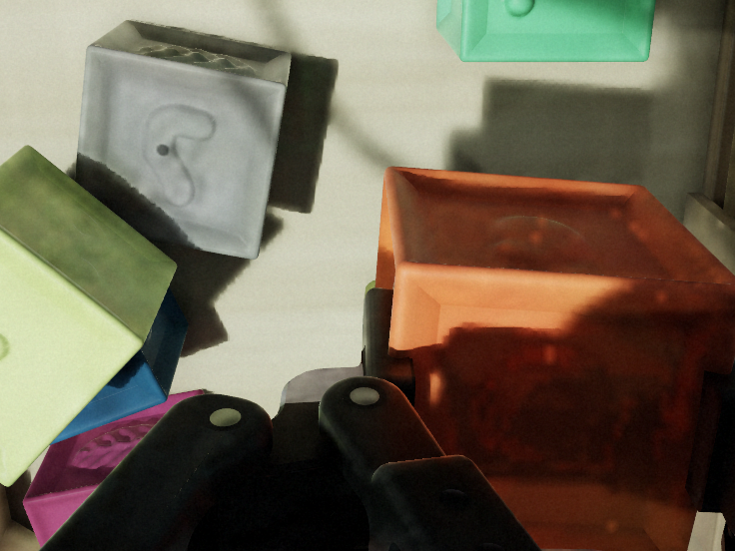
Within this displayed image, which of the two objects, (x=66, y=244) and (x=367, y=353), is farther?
(x=66, y=244)

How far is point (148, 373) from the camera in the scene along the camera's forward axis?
28.2 cm

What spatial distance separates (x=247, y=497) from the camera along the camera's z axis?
11.8cm

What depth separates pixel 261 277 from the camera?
1.079ft

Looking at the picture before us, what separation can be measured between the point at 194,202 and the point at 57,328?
0.06 m

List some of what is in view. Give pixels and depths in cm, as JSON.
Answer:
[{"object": "grey block", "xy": [151, 146], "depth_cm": 25.6}]

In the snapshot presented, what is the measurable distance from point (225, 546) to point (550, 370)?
5.6 cm

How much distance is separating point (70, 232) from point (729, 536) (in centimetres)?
17.2

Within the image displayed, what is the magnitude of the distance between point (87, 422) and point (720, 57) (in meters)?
0.24

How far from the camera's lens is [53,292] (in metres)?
0.21

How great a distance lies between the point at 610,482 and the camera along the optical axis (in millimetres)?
151

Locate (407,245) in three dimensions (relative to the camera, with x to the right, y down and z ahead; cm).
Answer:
(0.6, -0.5, 14.1)

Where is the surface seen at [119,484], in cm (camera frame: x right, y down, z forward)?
(-2.8, 2.4, 10.4)

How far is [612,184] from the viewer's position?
0.596 feet

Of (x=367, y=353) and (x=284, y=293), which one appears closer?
(x=367, y=353)

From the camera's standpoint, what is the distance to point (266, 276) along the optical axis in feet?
1.08

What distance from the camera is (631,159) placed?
317mm

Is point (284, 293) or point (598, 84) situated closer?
point (598, 84)
